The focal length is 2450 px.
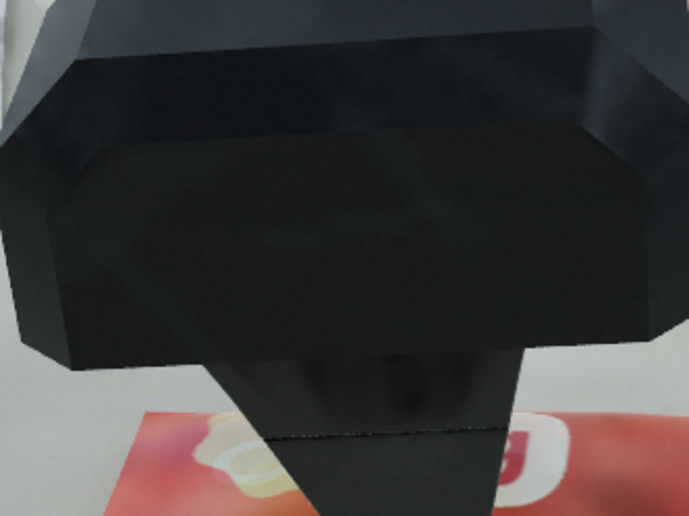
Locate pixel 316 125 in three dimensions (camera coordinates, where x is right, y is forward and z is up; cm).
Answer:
(-0.2, 20.3, 1.1)

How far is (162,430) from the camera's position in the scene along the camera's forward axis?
0.343m

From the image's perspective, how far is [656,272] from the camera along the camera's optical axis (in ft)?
0.684

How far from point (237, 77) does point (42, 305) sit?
28 millimetres

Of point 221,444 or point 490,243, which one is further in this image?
point 221,444

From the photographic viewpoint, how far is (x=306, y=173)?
20.5cm

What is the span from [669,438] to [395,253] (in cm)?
13.9

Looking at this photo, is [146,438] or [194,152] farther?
[146,438]

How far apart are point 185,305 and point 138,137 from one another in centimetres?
1.6

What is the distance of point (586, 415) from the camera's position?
1.125 feet

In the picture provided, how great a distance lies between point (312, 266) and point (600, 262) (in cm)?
2.4

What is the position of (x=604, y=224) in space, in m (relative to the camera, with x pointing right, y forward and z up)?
(0.022, 0.206, 0.003)

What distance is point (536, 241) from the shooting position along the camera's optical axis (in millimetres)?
207

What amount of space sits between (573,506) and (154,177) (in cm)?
12.9

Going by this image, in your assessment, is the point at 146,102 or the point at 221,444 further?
the point at 221,444

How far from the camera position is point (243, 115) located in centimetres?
20.4

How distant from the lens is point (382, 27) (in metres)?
0.207

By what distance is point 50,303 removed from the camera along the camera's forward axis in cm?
21.3

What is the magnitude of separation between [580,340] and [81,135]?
0.046 meters

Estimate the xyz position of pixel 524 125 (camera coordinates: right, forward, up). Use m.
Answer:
(0.015, 0.202, 0.011)

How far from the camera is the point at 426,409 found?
0.901 feet
